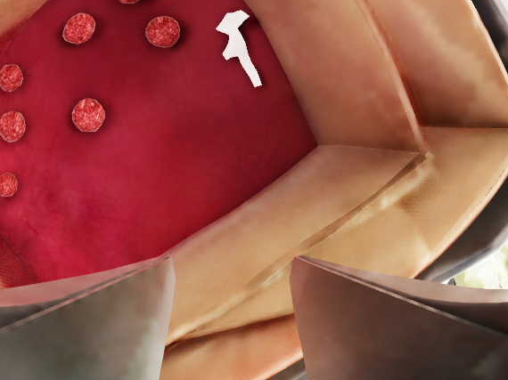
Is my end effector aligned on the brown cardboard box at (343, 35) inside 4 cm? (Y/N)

N

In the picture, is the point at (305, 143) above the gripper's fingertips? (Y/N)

Y

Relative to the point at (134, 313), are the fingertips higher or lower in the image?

higher

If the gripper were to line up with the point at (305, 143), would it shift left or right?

right

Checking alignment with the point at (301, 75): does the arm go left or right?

right

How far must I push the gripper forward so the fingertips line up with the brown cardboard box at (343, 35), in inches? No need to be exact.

about 5 in

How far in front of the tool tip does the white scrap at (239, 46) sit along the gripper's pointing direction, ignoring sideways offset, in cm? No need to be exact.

about 23 cm

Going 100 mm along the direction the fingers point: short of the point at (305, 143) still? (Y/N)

Y

